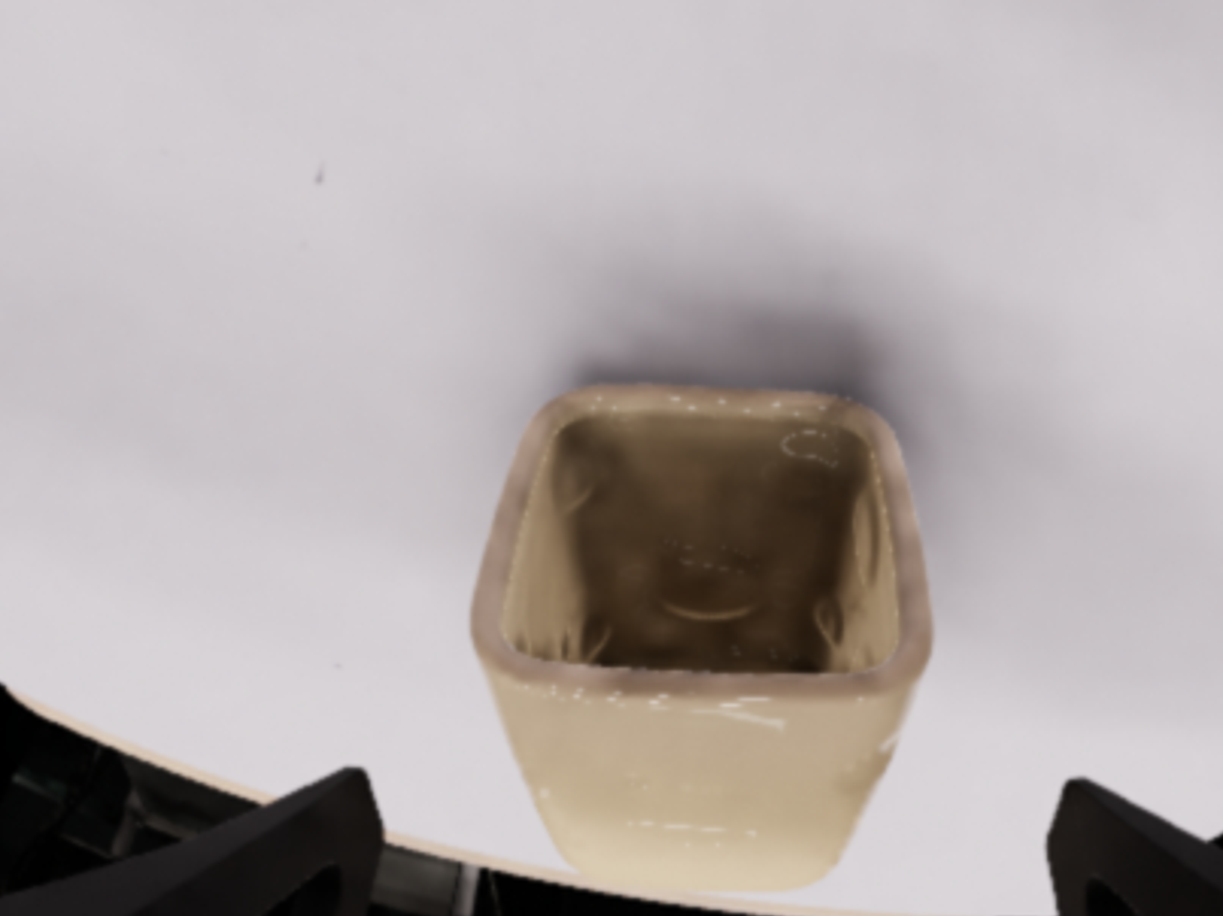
Check whether the width of the beige square cup is under 0.06 m.
(a) Yes
(b) No
=> (b) No
What's the camera depth reading for the beige square cup?
(a) 0.43 m
(b) 0.24 m
(c) 0.76 m
=> (b) 0.24 m
